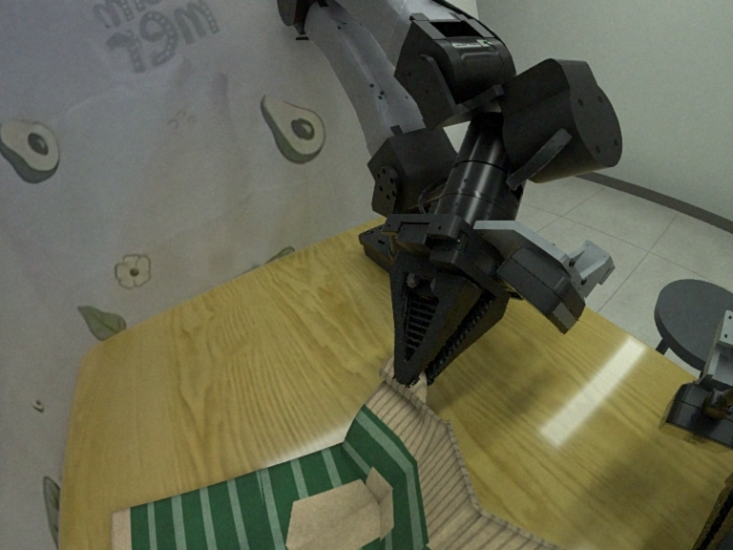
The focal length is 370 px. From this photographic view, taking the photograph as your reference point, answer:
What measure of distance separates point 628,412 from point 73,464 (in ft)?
1.740

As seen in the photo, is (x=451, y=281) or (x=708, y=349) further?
(x=708, y=349)

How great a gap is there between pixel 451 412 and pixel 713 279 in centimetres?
194.0

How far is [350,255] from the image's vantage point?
51.6cm

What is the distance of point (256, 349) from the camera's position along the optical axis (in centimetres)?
38.2

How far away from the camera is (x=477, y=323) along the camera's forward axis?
225 millimetres

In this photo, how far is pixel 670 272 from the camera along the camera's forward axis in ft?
4.507

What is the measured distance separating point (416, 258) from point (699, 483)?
0.920ft

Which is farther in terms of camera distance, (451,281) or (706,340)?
(706,340)

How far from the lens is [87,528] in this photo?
0.661ft

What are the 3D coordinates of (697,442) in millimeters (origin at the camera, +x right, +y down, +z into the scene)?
(164, 83, 114)

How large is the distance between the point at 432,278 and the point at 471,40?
18.1 centimetres

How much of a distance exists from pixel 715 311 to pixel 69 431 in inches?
48.04

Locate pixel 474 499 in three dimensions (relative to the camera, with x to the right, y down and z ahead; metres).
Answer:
(0.045, 0.094, 0.128)

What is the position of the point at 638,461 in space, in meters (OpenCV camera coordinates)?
(0.201, 0.138, 0.193)

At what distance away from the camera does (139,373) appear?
37.2cm

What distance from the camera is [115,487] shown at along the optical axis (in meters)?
0.242

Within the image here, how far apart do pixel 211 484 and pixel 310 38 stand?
472 mm

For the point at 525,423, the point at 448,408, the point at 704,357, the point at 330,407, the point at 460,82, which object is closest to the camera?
the point at 460,82

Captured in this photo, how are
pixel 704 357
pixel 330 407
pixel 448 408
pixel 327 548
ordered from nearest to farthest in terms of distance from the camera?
1. pixel 327 548
2. pixel 448 408
3. pixel 330 407
4. pixel 704 357

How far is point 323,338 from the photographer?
0.380 m

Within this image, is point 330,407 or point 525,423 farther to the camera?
point 330,407

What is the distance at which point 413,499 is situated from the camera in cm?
17.1
